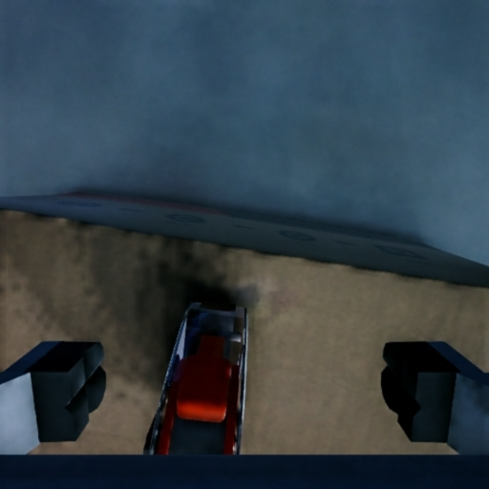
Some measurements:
Describe the move, relative to the hand, that would put the fingertips at pixel [92, 58]. Answer in inches. left by 4 inches; up by 5 inches; forward by 7 inches
Q: how far are the fingertips from pixel [320, 279]? Answer in inches. 2 inches
Relative to my gripper, is the tape measure near [195, 359] on the left or the right? left
The distance from the gripper fingertips to pixel [328, 97] is what? Answer in inches. 8 inches
